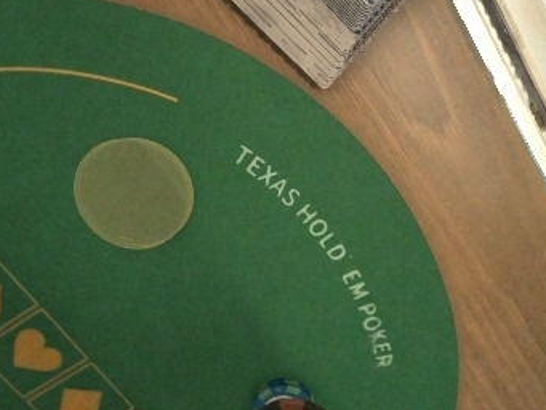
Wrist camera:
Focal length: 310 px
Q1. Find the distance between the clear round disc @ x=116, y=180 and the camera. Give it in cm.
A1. It's roughly 17.2 cm from the lens.

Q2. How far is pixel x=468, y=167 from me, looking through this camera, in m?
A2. About 0.164 m.

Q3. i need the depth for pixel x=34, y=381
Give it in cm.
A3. Pixel x=34, y=381 sits about 22.6 cm away.

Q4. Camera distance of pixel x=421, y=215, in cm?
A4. 17.4 cm from the camera.

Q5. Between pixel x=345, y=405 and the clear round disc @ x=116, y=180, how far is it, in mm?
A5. I'd say 199 mm.

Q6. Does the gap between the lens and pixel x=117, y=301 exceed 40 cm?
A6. No.

